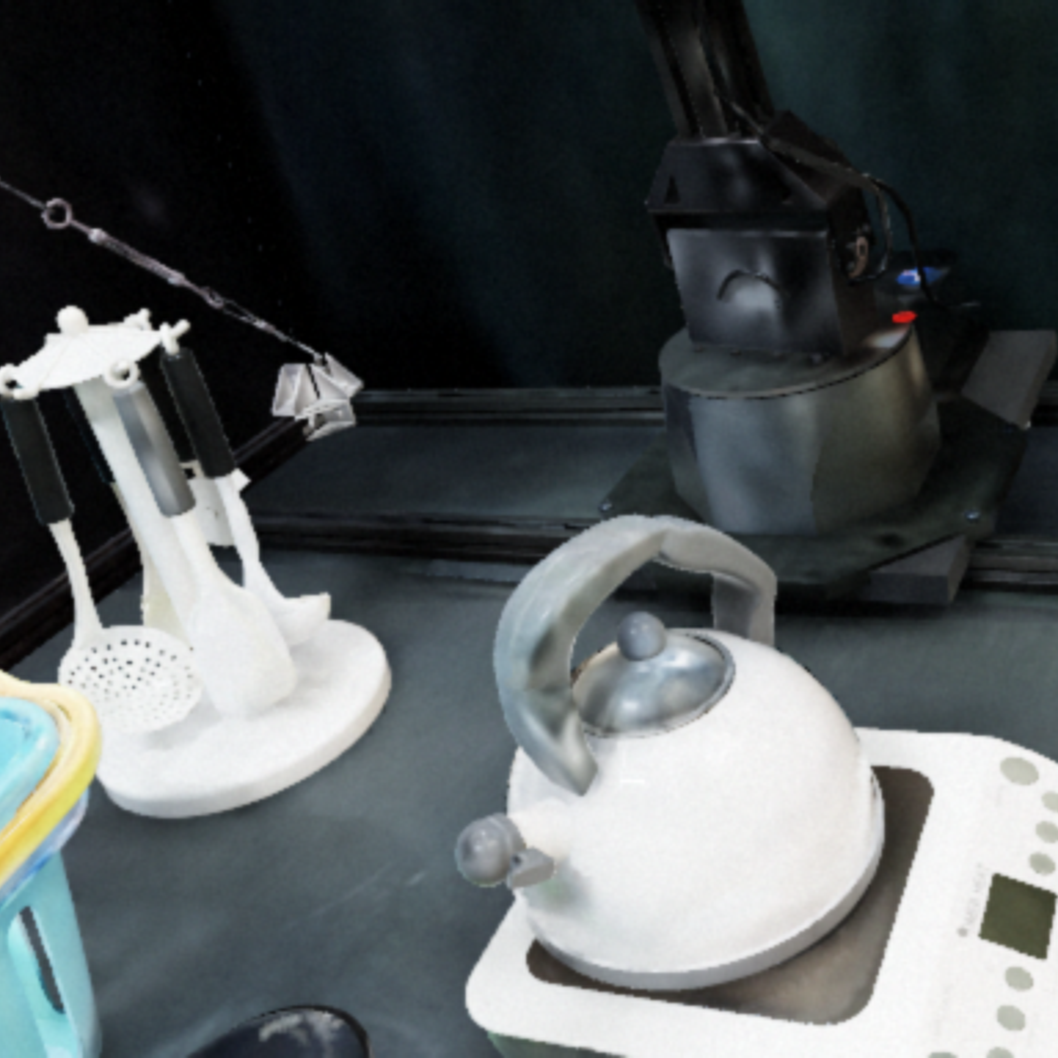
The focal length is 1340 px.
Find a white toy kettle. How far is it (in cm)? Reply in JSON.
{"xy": [739, 852], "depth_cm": 38.8}
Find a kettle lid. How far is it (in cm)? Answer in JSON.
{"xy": [665, 681], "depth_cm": 40.2}
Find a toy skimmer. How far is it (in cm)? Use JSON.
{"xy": [45, 475], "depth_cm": 57.3}
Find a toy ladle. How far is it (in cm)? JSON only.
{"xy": [199, 428], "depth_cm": 58.0}
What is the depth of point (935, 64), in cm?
74.7
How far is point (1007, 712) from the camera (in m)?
0.539
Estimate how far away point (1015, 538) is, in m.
0.617
